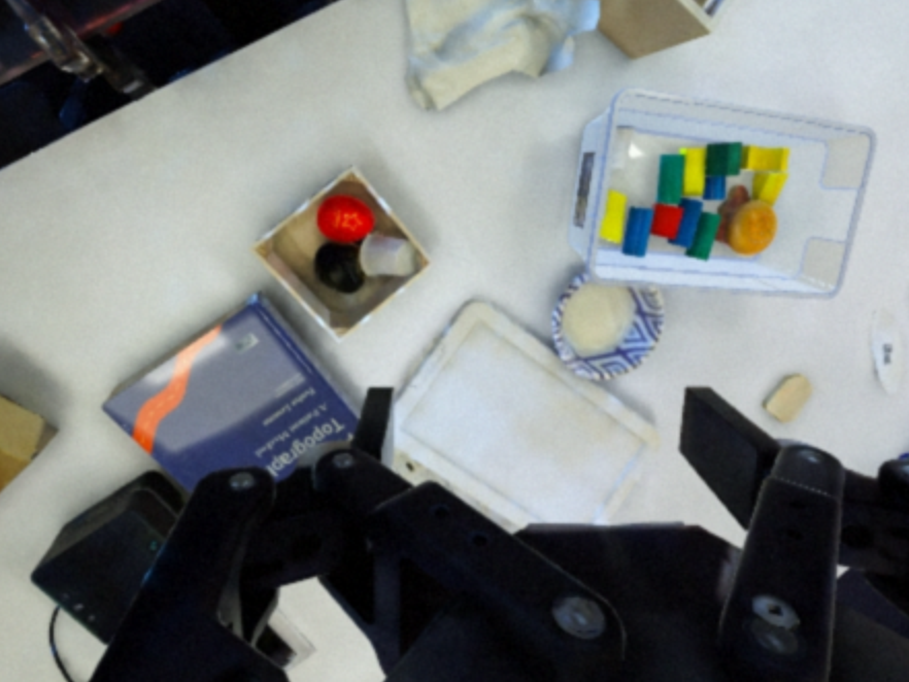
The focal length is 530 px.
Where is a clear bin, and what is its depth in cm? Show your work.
Pixel: (802, 258)
Endpoints: (577, 179), (857, 226)
Apparent size = √((857 - 577)² + (226 - 179)²) = 284 px
True size ≈ 33.2 cm
Depth = focal length · true size / apparent size = 530 · 33.2 / 284 = 62.0 cm
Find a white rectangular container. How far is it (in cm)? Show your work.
Pixel: (510, 394)
Endpoints: (473, 496), (567, 367)
Apparent size = √((567 - 473)² + (496 - 367)²) = 160 px
True size ≈ 19.5 cm
Depth = focal length · true size / apparent size = 530 · 19.5 / 160 = 64.6 cm
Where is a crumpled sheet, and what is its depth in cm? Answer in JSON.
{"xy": [473, 33], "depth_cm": 55.8}
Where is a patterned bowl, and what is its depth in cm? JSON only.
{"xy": [607, 336], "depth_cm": 69.9}
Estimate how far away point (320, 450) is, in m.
0.12
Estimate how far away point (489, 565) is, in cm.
7.5
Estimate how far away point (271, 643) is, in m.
0.73
